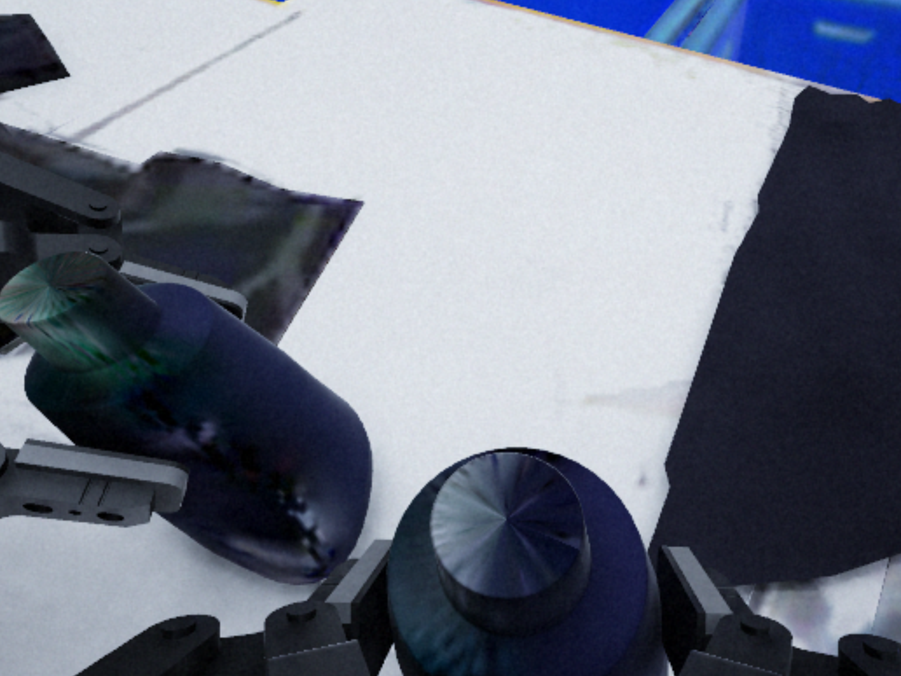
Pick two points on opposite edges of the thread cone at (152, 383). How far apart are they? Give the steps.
Physical size ≈ 13.5 cm
Edges: (10, 280), (361, 534)
Apparent size = √((361 - 10)² + (534 - 280)²) = 433 px
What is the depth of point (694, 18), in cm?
87.2
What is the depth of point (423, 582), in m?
0.115
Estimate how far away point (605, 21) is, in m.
1.126
